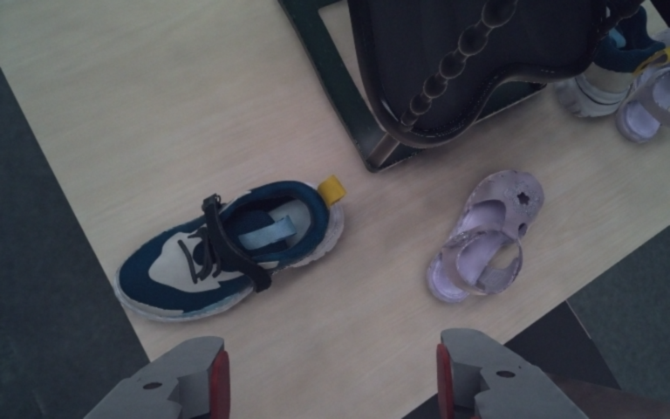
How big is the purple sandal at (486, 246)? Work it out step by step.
Physical size ≈ 16.7 cm
Edge pixels: (454, 302), (529, 173)
Apparent size = √((529 − 454)² + (302 − 173)²) = 149 px
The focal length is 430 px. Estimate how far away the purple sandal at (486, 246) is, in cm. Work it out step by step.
Distance from the camera = focal length × physical size / apparent size = 430 × 16.7 / 149 = 48.2 cm
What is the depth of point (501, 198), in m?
0.457
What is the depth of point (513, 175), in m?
0.476
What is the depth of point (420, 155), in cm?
50.1
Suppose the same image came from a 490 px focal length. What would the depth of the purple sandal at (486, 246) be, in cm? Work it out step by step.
Distance from the camera = focal length × physical size / apparent size = 490 × 16.7 / 149 = 54.9 cm
